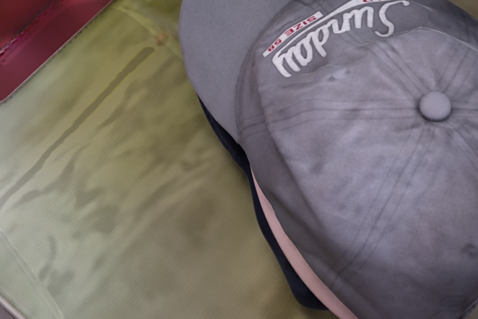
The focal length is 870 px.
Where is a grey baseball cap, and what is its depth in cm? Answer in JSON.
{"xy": [431, 181], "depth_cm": 42.8}
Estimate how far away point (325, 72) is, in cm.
45.8
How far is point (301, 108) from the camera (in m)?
0.45
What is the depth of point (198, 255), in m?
0.58
